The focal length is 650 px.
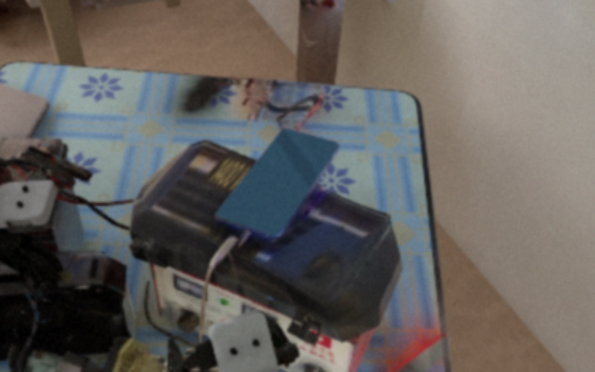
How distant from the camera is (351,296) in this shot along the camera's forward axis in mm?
739

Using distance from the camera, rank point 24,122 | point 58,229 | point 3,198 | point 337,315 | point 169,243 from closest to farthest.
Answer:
point 3,198, point 337,315, point 169,243, point 58,229, point 24,122

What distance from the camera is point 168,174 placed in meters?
0.843

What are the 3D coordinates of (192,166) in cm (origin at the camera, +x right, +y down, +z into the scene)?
(-13.6, -2.5, 85.4)

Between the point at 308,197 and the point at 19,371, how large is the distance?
1.396 ft

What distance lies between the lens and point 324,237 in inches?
30.94

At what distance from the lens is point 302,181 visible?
0.828 m

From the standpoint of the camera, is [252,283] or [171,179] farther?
[171,179]

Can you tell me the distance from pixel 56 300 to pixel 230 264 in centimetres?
31.2

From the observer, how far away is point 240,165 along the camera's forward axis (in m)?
0.859

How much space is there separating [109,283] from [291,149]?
0.917 feet

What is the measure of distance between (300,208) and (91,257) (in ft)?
0.869

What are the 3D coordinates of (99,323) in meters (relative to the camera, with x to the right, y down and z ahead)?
(-0.280, 0.194, 0.954)

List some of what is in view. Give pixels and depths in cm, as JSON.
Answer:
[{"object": "thin cable", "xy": [212, 267], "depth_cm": 74.9}, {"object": "smartphone", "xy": [279, 179], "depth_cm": 82.9}, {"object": "black housing", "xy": [346, 257], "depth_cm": 76.6}]

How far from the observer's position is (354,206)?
2.674 feet

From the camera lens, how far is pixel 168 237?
0.800 meters

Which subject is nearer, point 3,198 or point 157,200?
point 3,198

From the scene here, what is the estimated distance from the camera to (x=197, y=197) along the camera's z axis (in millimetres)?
822
